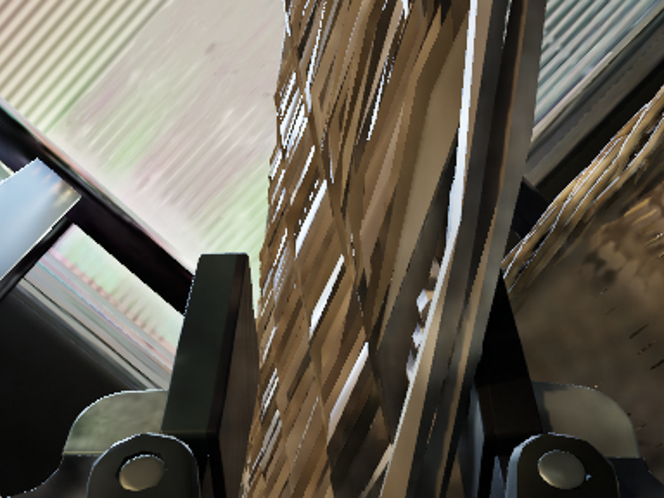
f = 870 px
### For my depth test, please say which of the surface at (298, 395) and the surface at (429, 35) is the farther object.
surface at (298, 395)

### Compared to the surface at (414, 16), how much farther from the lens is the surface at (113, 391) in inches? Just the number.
64.8

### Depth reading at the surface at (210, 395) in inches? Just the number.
4.2

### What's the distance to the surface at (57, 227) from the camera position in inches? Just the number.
63.4

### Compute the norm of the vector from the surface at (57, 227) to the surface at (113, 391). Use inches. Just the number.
14.8

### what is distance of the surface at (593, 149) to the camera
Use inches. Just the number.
68.2

